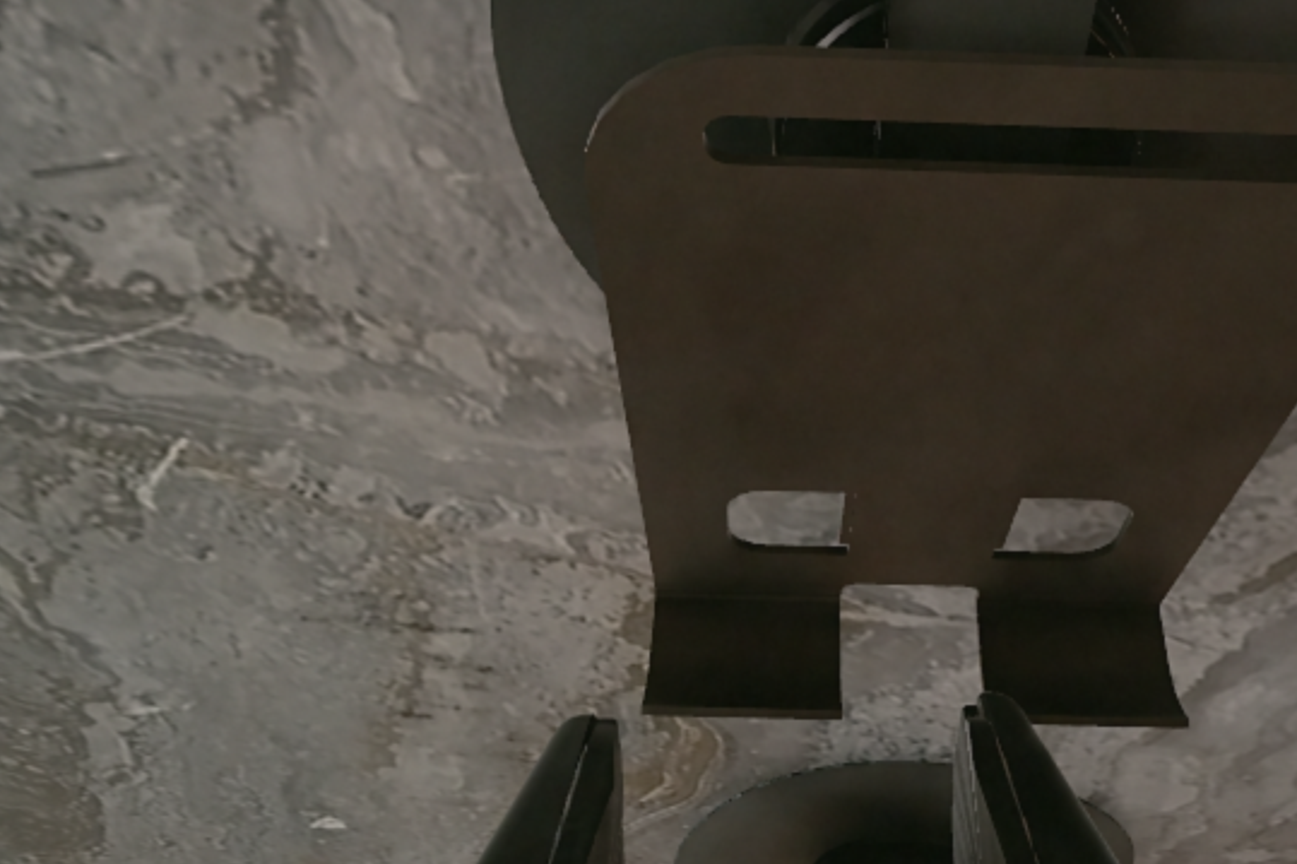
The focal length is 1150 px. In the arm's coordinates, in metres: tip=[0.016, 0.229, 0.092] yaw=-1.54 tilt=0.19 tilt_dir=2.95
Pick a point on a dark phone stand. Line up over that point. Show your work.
Dark phone stand: at (1144, 8)
Where the gripper would land: (800, 375)
Gap right in the picture ≈ 0.030 m
Gap up in the picture ≈ 0.047 m
Picture right, in the arm's axes = (cos(yaw), sin(yaw)) = (cos(-1.54), sin(-1.54)) = (0.031, -1.000)
Picture up, in the arm's axes = (-sin(yaw), cos(yaw)) = (1.000, 0.031)
Move = gap right × picture right + gap up × picture up = 0.030 × (0.031, -1.000) + 0.047 × (1.000, 0.031) = (0.048, -0.029) m
Goal = tip + move = (0.016, 0.229) + (0.048, -0.029) = (0.064, 0.200) m
Length of the move = √(0.048² + (-0.029)²) = 0.056 m
Lined up before the move (within 0.02 m)? 0.056 ≥ 0.02, so no
